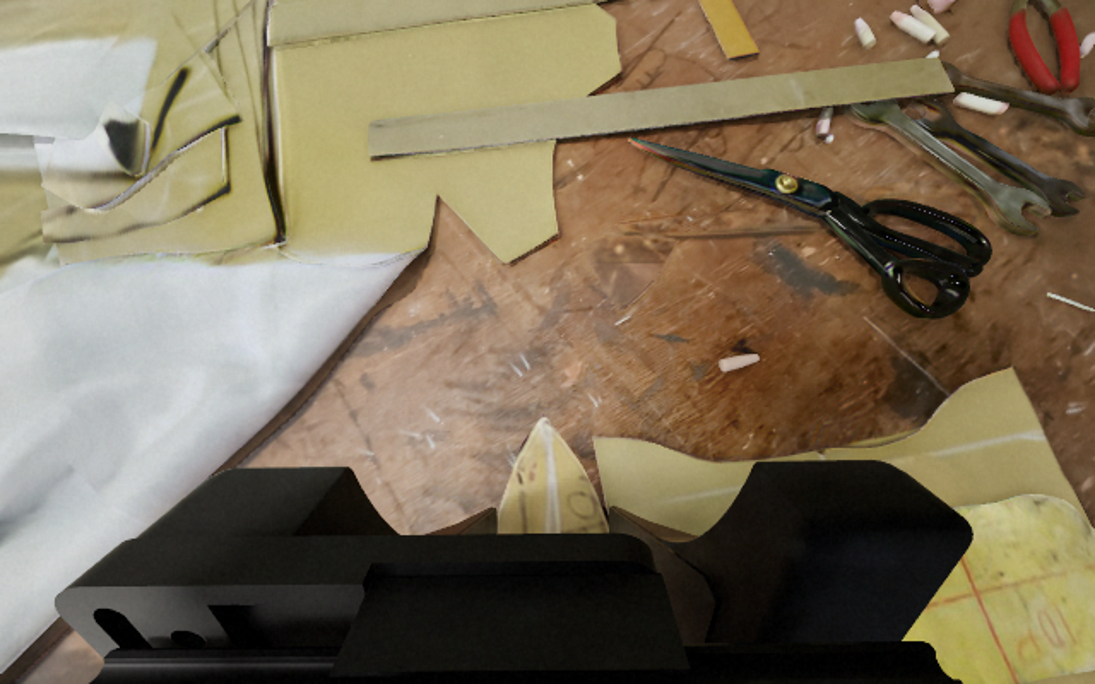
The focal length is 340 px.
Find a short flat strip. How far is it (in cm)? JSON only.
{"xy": [493, 123], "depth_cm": 28.1}
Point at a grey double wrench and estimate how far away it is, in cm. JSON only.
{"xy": [916, 139], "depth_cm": 26.8}
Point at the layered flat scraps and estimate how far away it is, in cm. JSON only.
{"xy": [168, 110], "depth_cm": 27.8}
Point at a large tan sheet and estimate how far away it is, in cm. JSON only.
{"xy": [308, 178], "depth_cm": 27.0}
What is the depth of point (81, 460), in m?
0.198
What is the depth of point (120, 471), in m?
0.199
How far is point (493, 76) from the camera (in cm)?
29.7
